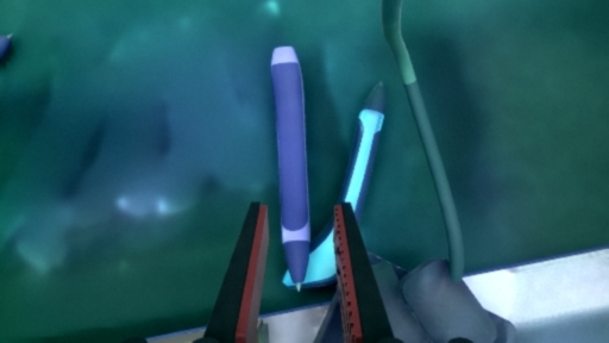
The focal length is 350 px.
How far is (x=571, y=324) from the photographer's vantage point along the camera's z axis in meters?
0.244

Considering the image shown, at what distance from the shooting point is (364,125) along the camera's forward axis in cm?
26.8

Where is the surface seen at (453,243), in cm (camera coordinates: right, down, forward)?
(8.6, 4.1, 20.0)

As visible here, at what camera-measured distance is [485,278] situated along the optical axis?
0.251m

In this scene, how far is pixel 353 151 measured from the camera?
26.6 centimetres

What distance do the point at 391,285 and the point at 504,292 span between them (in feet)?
0.326

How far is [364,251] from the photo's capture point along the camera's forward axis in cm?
13.5

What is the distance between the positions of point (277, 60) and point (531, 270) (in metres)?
0.241

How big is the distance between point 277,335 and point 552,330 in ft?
0.630

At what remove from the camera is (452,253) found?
0.659ft

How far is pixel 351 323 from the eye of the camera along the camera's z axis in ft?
0.356

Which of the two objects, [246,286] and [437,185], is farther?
[437,185]

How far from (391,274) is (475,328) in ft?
0.176

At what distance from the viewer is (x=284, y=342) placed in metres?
0.242

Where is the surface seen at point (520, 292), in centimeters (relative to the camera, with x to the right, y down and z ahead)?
(15.4, 8.6, 24.9)

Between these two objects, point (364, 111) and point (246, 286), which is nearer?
point (246, 286)

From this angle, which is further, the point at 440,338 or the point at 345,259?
the point at 440,338
